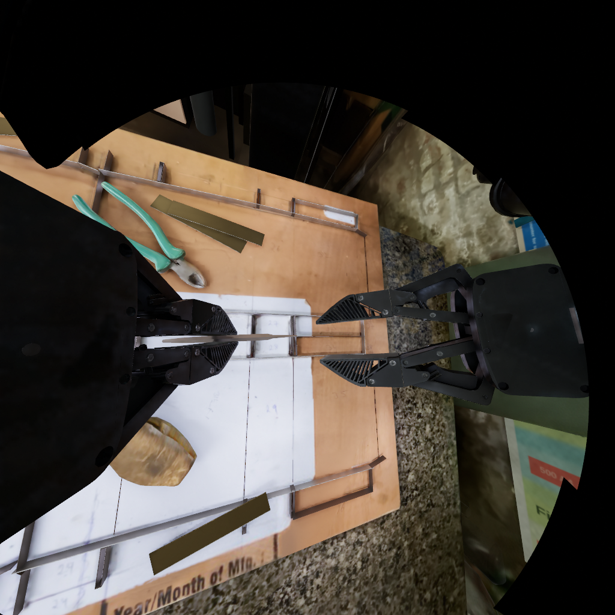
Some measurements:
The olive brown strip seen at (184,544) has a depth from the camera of 21cm.
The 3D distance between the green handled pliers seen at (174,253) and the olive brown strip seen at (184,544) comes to 35cm.
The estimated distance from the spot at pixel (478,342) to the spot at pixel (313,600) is 44cm.
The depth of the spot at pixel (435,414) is 39cm.
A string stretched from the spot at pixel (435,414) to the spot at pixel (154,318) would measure 52cm.
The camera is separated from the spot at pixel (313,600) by 26cm.
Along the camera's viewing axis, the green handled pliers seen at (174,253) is 24cm out.
